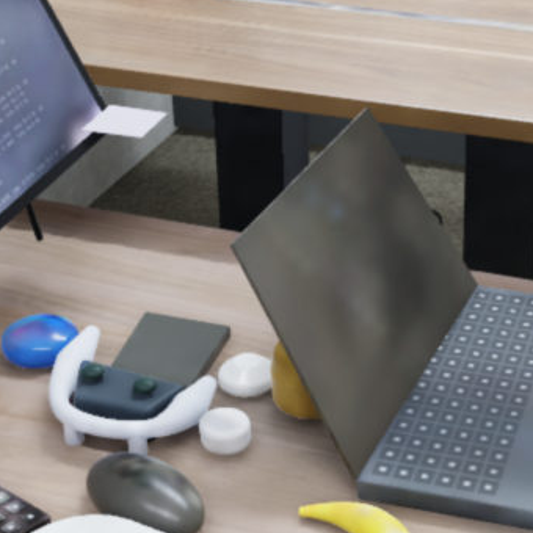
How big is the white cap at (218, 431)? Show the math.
Actual size ≈ 4.3 cm
Endpoints: (199, 431), (250, 431)
Size in the image = 250 − 199 = 51 px
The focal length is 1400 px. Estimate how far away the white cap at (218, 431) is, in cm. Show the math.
Distance from the camera = focal length × actual size / size in the image = 1400 × 4.3 / 51 = 118.0 cm
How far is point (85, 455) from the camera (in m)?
1.21
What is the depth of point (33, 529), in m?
1.11
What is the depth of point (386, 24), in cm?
170.8
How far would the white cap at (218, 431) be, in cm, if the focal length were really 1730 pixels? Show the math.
Distance from the camera = focal length × actual size / size in the image = 1730 × 4.3 / 51 = 145.9 cm
